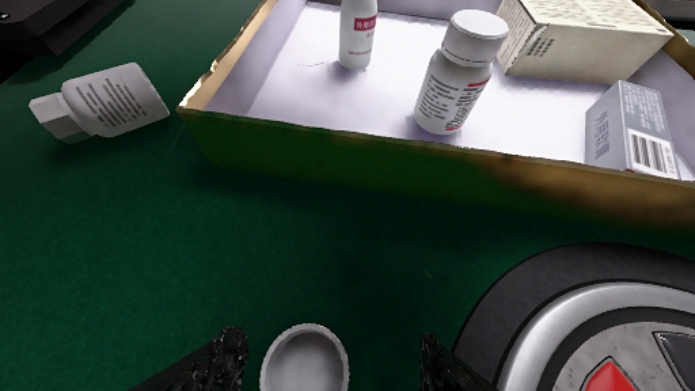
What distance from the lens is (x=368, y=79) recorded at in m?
0.20

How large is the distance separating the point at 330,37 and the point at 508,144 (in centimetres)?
17.9

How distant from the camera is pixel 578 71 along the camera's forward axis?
20.8 centimetres

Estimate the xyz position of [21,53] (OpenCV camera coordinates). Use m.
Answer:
(-0.243, -0.106, 0.188)

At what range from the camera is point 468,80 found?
0.14 meters

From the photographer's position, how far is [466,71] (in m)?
0.14

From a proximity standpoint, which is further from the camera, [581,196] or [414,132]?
[414,132]

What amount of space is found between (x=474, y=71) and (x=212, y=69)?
14.0 cm

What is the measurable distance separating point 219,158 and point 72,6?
0.633ft

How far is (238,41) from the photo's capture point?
151 millimetres

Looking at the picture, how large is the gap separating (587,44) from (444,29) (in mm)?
118

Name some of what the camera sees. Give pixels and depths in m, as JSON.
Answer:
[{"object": "small white medicine bottle", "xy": [447, 86], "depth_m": 0.142}, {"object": "white pill bottle", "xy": [76, 106], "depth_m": 0.133}]

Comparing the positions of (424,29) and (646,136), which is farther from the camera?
(424,29)

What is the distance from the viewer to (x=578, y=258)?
5.19 inches

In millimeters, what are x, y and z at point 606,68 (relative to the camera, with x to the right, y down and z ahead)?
(210, -103, 205)

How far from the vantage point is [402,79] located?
0.20m

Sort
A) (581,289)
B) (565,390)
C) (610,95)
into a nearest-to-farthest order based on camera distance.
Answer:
(565,390), (581,289), (610,95)

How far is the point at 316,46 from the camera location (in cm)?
22.4
